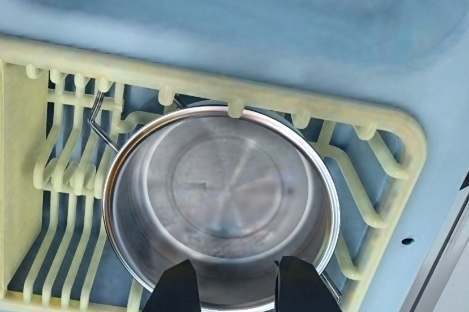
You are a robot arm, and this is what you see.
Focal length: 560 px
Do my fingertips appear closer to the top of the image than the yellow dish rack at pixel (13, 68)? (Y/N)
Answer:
N.
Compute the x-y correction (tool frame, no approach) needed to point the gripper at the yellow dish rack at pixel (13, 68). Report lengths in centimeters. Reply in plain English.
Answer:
The planar move that aligns the end effector with the yellow dish rack is 8.0 cm to the left and 5.0 cm up.
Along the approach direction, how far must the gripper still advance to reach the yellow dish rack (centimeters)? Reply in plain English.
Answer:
The gripper's remaining advance to be level with the yellow dish rack is 5.8 cm.
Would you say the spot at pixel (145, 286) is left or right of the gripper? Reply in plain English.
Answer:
The lateral correction needed for the spot at pixel (145, 286) is to the left.
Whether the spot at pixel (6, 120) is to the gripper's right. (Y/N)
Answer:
N.
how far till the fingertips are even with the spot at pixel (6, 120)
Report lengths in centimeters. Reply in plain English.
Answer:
The fingertips would draw even with the spot at pixel (6, 120) after a forward move of 5.6 cm.
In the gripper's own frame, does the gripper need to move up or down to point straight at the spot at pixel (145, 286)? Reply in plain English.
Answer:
For pointing at the spot at pixel (145, 286), the required vertical shift in the tool frame is down.
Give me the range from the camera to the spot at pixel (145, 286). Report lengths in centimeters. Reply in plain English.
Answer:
The spot at pixel (145, 286) lies at roughly 25.2 cm from the camera.
